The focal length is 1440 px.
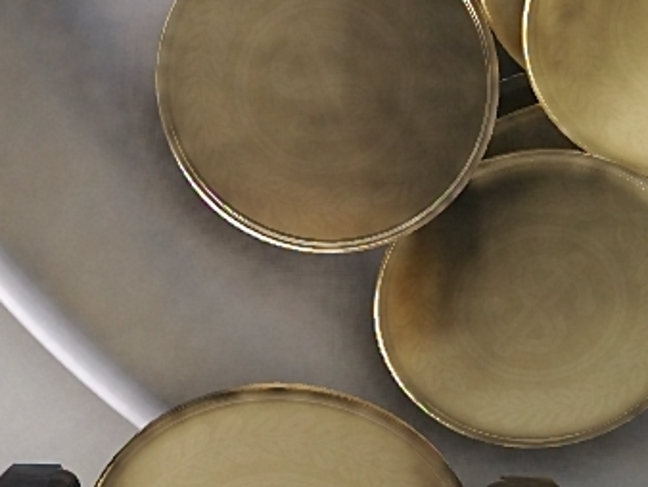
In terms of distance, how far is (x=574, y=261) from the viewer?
14.8 centimetres

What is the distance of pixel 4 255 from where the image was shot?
0.449ft

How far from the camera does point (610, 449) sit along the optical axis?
16.1cm

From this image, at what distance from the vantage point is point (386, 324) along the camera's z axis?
150mm

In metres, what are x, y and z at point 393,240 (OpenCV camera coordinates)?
(0.007, 0.000, 0.145)

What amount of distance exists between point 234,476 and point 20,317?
0.034 m

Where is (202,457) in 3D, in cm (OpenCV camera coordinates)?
(-1.0, 1.7, 11.7)

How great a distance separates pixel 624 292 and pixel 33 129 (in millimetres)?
62

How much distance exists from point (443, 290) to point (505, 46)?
0.085ft

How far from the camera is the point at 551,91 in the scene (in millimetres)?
140

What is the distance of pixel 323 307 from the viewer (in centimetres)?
15.6

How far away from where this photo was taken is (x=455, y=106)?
0.140 metres

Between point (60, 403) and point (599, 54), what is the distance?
72 millimetres

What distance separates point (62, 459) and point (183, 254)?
34 mm

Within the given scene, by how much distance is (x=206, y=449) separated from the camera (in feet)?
0.382

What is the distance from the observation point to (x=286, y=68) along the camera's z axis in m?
0.142

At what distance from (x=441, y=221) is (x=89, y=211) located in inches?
1.40

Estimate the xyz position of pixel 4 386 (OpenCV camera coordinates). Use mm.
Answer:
(-37, 16, 163)
